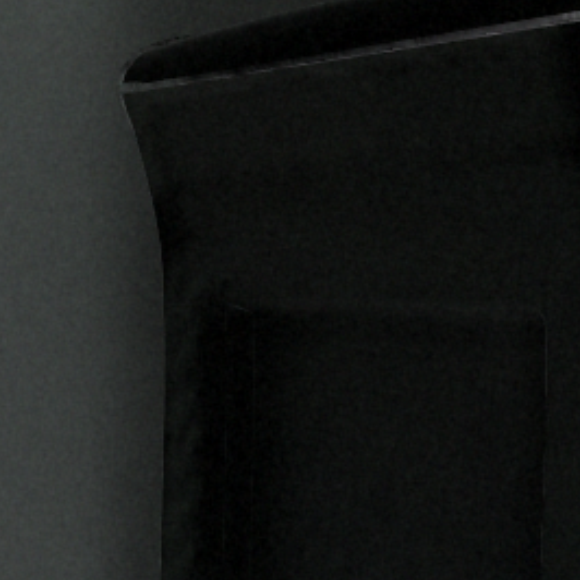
[request] Which is at less depth: the spot at pixel [77, 171] or the spot at pixel [511, 138]? Use a full sentence.
[reply] Between the spot at pixel [511, 138] and the spot at pixel [77, 171], the nearer to the camera turns out to be the spot at pixel [511, 138].
[request] Estimate how far from the lens the spot at pixel [352, 286] is. Use a full sentence.
[reply] The z-distance from the camera to the spot at pixel [352, 286] is 34.0 cm.
[request] Give me the range from the camera to the spot at pixel [110, 334]. Use a full sentence.
[reply] The spot at pixel [110, 334] appears at a camera distance of 48.1 cm.
[request] What depth would a depth sensor at the camera report for the spot at pixel [450, 70]? Use a full sentence.
[reply] In camera coordinates, the spot at pixel [450, 70] has a depth of 30.2 cm.
[request] camera to the spot at pixel [138, 393] distance pls
Use a full sentence.
[reply] The distance between the camera and the spot at pixel [138, 393] comes out to 48.9 cm.
[request] What's the range from the camera to the spot at pixel [469, 417]? Use a full sentence.
[reply] In this image, the depth of the spot at pixel [469, 417] is roughly 32.4 cm.
[request] Compute the norm of the vector from the spot at pixel [450, 70] to the spot at pixel [469, 417]. Use a full sentence.
[reply] The real-world distance between the spot at pixel [450, 70] and the spot at pixel [469, 417] is approximately 7.8 cm.
